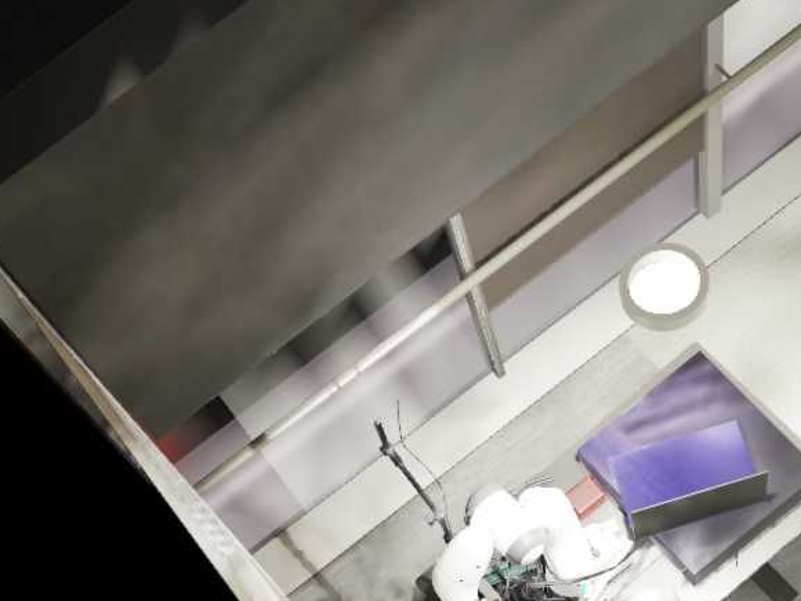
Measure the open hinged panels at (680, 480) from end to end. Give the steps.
Actual span: about 35.6 cm
Endpoints: (621, 499), (750, 460)
Apparent span = sqrt((750 - 621)^2 + (499 - 460)^2) = 135 px
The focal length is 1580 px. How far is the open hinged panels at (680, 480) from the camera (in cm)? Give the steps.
Depth = focal length * actual span / apparent span = 1580 * 35.6 / 135 = 416.7 cm
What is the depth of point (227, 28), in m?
3.211
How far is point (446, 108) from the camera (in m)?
3.905
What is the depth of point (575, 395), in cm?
550.0
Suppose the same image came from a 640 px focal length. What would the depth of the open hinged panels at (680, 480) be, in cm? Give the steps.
Depth = focal length * actual span / apparent span = 640 * 35.6 / 135 = 168.8 cm
